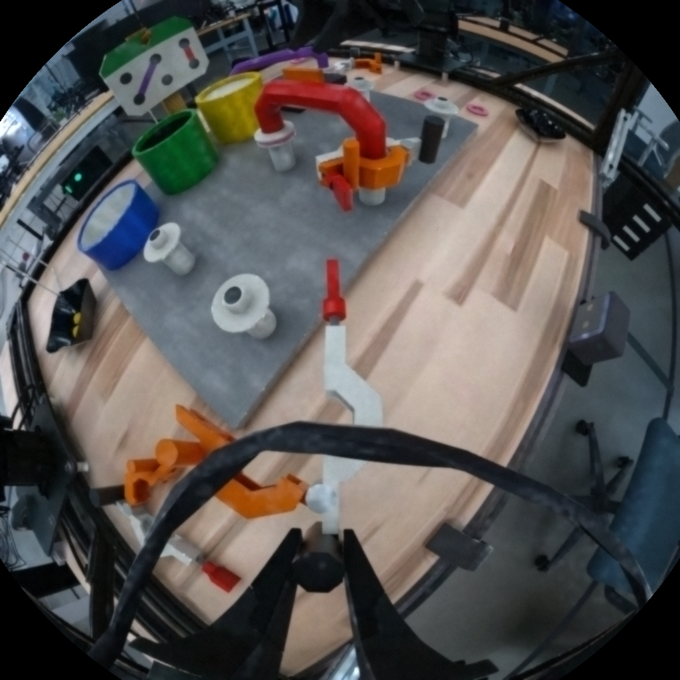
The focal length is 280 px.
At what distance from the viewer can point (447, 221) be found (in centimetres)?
23.2

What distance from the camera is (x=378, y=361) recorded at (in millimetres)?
201

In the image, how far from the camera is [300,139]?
0.888ft

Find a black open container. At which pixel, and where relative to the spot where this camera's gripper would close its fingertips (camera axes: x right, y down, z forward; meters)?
(84, 295), offset (-0.284, -0.132, 0.124)

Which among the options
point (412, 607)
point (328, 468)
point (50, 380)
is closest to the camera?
point (328, 468)

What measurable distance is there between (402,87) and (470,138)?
0.621 ft

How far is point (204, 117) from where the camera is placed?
0.249 meters

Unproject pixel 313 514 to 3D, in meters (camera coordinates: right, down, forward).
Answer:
(-0.019, 0.125, 0.173)

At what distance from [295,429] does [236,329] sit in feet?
0.432

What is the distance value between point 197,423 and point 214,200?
0.808 feet

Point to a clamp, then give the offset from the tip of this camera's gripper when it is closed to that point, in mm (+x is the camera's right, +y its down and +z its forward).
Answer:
(240, 496), offset (-34, -17, 1)

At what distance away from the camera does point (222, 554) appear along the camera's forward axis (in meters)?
0.166

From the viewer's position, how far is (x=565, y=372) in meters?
0.180

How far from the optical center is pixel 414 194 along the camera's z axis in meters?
0.227

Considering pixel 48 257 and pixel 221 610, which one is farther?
pixel 48 257

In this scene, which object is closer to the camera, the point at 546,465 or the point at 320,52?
the point at 320,52

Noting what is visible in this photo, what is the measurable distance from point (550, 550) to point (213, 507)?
1355 millimetres

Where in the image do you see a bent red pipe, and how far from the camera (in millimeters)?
(370, 146), 165 millimeters

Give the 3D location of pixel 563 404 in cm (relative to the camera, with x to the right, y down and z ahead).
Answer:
(93.6, 26.8, 88.2)

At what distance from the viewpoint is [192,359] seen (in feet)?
0.659
